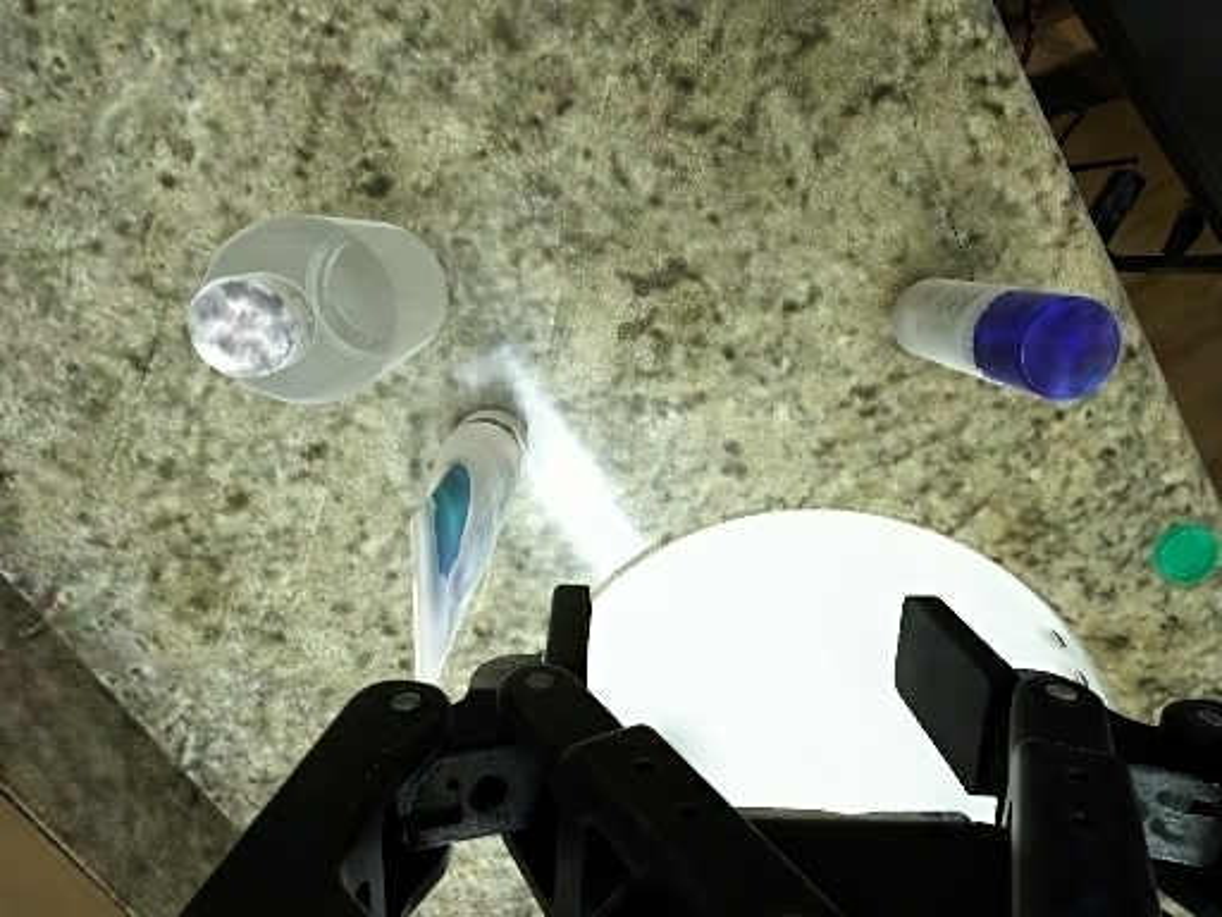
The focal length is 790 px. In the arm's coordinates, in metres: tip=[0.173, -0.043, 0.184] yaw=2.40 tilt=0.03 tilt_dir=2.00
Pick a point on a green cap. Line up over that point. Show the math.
Green cap: at (1196, 555)
Spot straight below the gripper: (649, 410)
Offset right in the picture: about 0.296 m
Offset up in the picture: about -0.071 m
Picture right, in the arm's axes = (cos(yaw), sin(yaw)) = (cos(2.40), sin(2.40)) = (-0.737, 0.675)
Picture up, in the arm's axes = (-sin(yaw), cos(yaw)) = (-0.675, -0.737)
Move = offset right * picture right + offset up * picture up = 0.296 * (-0.737, 0.675) + (-0.071) * (-0.675, -0.737) = (-0.170, 0.252) m
New position = tip + move = (0.173, -0.043) + (-0.170, 0.252) = (0.003, 0.209) m
Distance to move = sqrt((-0.170)^2 + 0.252^2) = 0.304 m
Lined up already (within 0.02 m)? 0.304 >= 0.02, so no
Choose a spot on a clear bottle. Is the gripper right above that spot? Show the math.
Clear bottle: at (359, 294)
Spot straight below the gripper: (649, 410)
Offset right in the picture: about -0.106 m
Offset up in the picture: about 0.061 m
Picture right, in the arm's axes = (cos(yaw), sin(yaw)) = (cos(2.40), sin(2.40)) = (-0.737, 0.675)
Picture up, in the arm's axes = (-sin(yaw), cos(yaw)) = (-0.675, -0.737)
Move = offset right * picture right + offset up * picture up = -0.106 * (-0.737, 0.675) + 0.061 * (-0.675, -0.737) = (0.037, -0.117) m
New position = tip + move = (0.173, -0.043) + (0.037, -0.117) = (0.210, -0.160) m
Distance to move = sqrt(0.037^2 + (-0.117)^2) = 0.123 m
Lined up (within 0.02 m)? 0.123 >= 0.02, so no
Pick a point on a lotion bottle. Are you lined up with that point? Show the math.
Lotion bottle: at (948, 306)
Spot straight below the gripper: (649, 410)
Offset right in the picture: about 0.118 m
Offset up in the picture: about 0.058 m
Picture right, in the arm's axes = (cos(yaw), sin(yaw)) = (cos(2.40), sin(2.40)) = (-0.737, 0.675)
Picture up, in the arm's axes = (-sin(yaw), cos(yaw)) = (-0.675, -0.737)
Move = offset right * picture right + offset up * picture up = 0.118 * (-0.737, 0.675) + 0.058 * (-0.675, -0.737) = (-0.126, 0.037) m
New position = tip + move = (0.173, -0.043) + (-0.126, 0.037) = (0.047, -0.006) m
Distance to move = sqrt((-0.126)^2 + 0.037^2) = 0.131 m
Lined up (within 0.02 m)? 0.131 >= 0.02, so no
